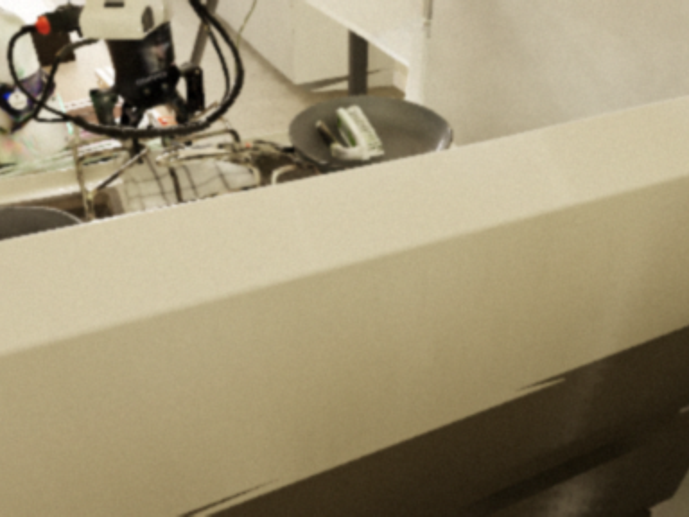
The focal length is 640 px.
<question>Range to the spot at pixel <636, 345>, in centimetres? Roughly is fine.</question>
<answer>48</answer>
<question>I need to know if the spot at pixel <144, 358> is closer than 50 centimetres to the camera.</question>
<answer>yep</answer>
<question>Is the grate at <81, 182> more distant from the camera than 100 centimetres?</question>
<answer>nope</answer>
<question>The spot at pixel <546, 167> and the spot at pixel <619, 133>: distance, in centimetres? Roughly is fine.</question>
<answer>7</answer>
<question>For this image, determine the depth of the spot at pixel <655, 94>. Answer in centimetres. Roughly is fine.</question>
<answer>62</answer>
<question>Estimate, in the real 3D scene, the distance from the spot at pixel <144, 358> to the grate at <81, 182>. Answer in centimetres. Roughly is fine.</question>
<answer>60</answer>
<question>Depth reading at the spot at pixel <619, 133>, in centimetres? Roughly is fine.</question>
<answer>40</answer>
